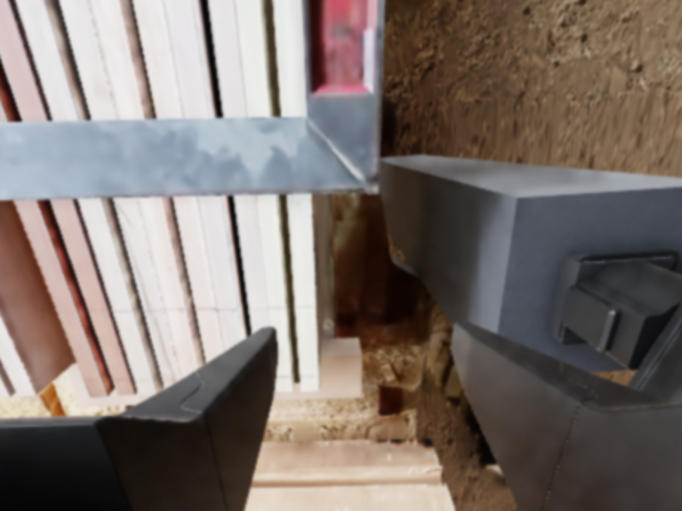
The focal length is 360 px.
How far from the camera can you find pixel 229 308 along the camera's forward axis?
24.9 cm

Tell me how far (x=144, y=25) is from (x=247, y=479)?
0.745ft

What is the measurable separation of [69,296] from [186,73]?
0.17 metres

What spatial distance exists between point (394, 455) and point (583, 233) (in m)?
0.33

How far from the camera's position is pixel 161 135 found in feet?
0.72

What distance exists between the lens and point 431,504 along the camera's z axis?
349 mm

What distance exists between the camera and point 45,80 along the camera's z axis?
0.692 feet

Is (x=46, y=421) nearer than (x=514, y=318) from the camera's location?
Yes

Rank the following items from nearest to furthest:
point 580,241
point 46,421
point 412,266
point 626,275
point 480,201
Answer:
point 46,421
point 626,275
point 580,241
point 480,201
point 412,266

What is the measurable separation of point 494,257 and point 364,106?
14.4 cm

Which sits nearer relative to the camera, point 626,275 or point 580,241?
point 626,275

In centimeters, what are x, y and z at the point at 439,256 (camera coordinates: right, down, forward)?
(11.0, 0.7, 41.4)

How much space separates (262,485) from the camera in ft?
1.30

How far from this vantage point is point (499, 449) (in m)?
0.08

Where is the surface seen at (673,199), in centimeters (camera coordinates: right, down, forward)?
(21.4, -3.2, 24.4)

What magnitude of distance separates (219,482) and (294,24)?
8.57 inches

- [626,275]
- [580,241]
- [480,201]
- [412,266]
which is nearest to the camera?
[626,275]

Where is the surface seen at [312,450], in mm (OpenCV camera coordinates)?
(-37, 252, 418)

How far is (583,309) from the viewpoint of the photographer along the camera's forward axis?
0.22 metres

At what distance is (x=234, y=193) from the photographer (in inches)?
9.00

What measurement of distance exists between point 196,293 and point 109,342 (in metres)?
0.08

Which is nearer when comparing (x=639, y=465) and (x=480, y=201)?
(x=639, y=465)

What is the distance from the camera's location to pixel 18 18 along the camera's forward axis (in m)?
0.21
